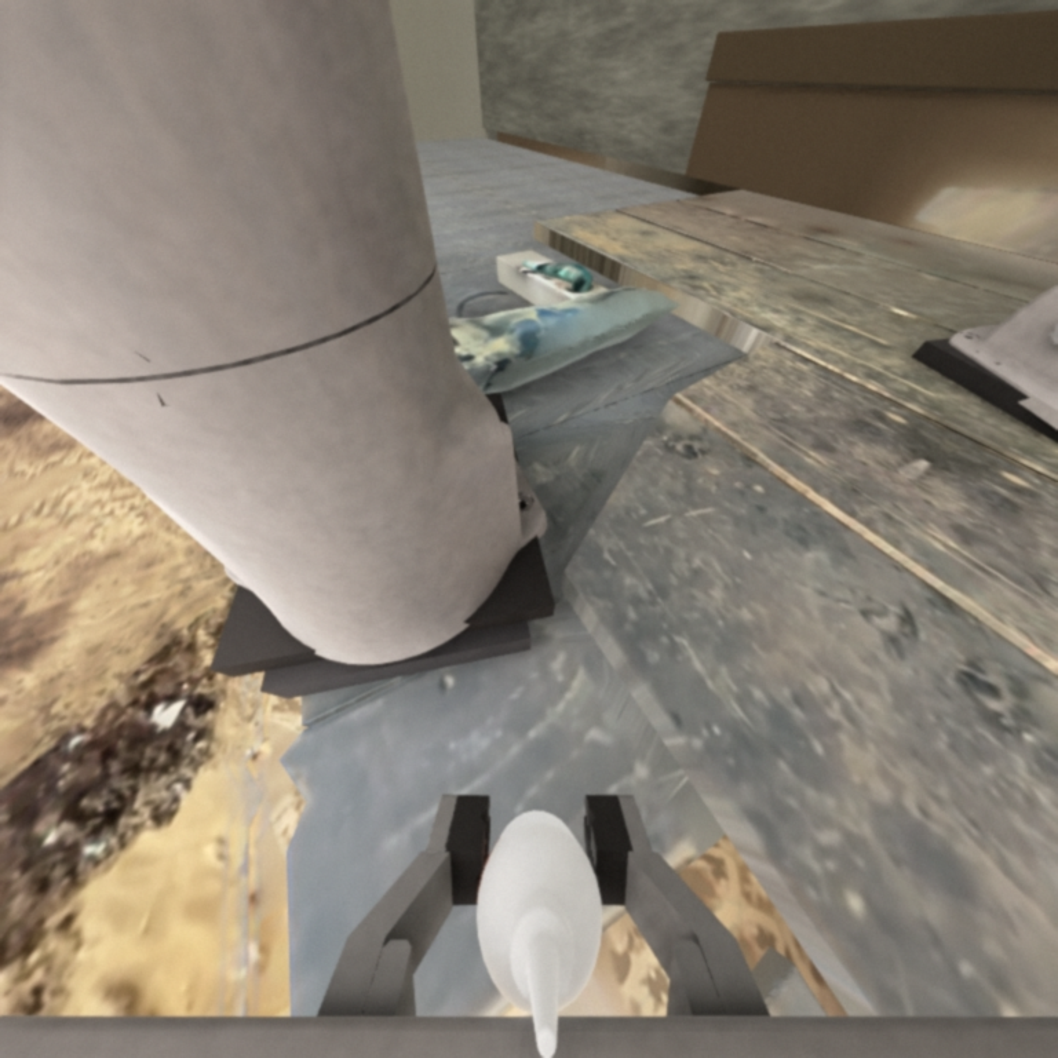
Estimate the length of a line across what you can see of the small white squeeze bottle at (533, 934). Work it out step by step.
True span ≈ 2.7 cm
Edges: (478, 934), (600, 934)
Span in pixels = 600 - 478 = 122 px
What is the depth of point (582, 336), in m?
0.33
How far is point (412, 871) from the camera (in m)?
0.08
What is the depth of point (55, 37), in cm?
3.6
